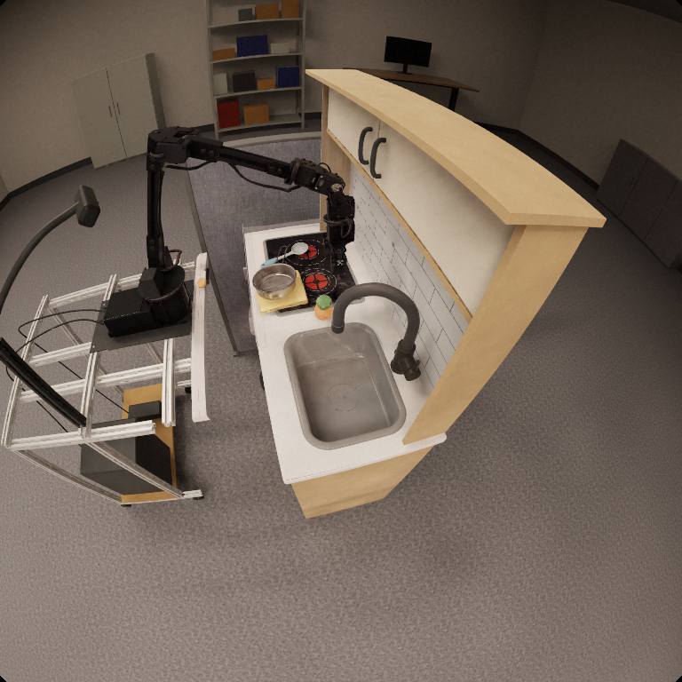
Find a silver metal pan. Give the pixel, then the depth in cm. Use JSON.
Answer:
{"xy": [281, 273], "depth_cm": 72.7}

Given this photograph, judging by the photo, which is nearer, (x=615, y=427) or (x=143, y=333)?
(x=143, y=333)

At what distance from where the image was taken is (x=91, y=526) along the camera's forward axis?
2.799ft

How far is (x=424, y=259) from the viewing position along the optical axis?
0.491 metres

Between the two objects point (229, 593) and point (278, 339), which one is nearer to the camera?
point (278, 339)

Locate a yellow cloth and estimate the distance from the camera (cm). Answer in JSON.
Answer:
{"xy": [294, 298], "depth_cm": 67.7}

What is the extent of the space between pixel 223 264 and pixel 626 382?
2.098 meters

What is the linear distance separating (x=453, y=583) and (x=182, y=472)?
103.1 centimetres

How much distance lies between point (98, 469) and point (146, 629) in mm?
618

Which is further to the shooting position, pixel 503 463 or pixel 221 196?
pixel 503 463

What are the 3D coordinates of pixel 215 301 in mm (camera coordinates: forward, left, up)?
(1552, 626, 197)

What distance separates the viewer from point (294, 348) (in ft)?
2.109

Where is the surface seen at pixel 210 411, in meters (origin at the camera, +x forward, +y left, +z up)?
(1.202, 0.509, -0.276)

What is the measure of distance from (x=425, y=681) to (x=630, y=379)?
71.60 inches

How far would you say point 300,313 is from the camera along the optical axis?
678 millimetres

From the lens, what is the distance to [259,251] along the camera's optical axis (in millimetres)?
799

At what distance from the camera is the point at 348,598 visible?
825 millimetres

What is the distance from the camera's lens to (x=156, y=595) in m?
0.754

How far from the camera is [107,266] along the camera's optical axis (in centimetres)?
170.6
